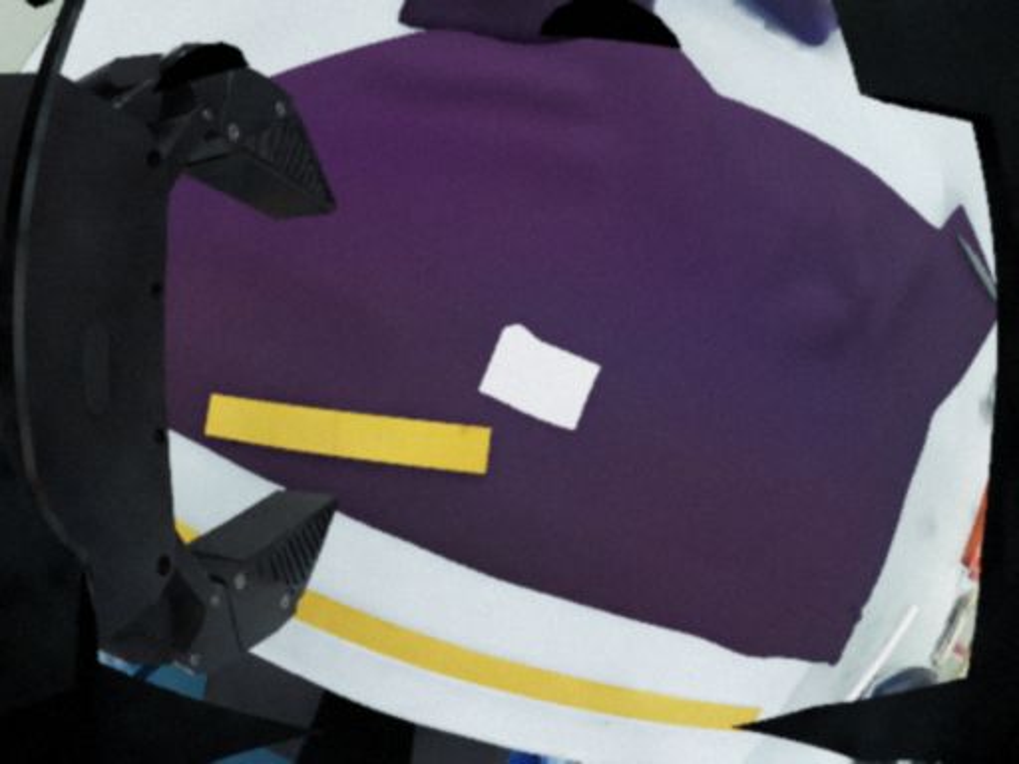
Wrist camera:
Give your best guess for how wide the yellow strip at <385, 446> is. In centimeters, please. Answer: Approximately 2.6 centimeters.
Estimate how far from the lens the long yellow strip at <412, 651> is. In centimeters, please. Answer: Estimated at 25.8 centimeters.
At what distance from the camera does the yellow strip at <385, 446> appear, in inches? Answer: 10.0 inches, roughly.
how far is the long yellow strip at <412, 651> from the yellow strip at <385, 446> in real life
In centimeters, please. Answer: Roughly 12.9 centimeters.
